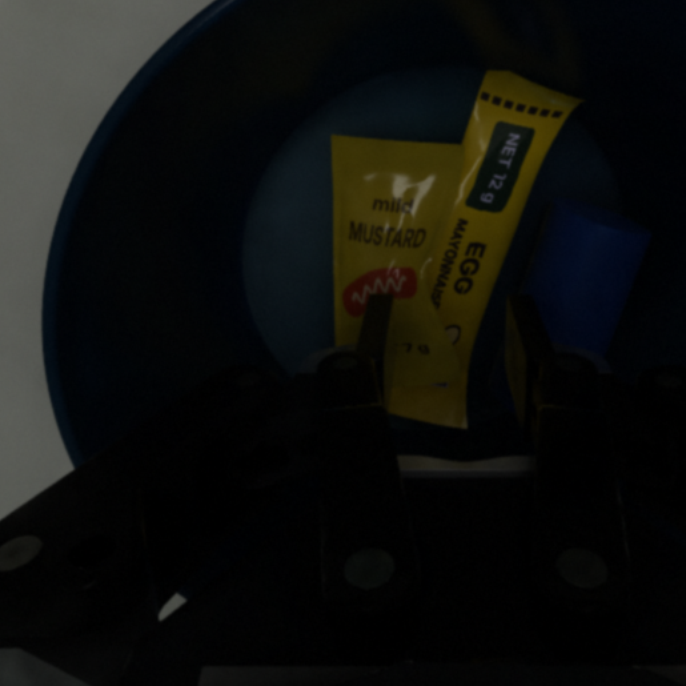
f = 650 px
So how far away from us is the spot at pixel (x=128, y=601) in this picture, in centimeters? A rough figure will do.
10 cm
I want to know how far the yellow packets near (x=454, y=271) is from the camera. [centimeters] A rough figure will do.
19 cm
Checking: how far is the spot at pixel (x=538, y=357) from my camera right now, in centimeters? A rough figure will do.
14 cm
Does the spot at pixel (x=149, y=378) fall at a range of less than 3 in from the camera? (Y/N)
N
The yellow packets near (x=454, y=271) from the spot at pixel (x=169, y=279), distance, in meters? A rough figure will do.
0.08 m
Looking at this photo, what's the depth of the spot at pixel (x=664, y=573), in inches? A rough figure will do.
3 in
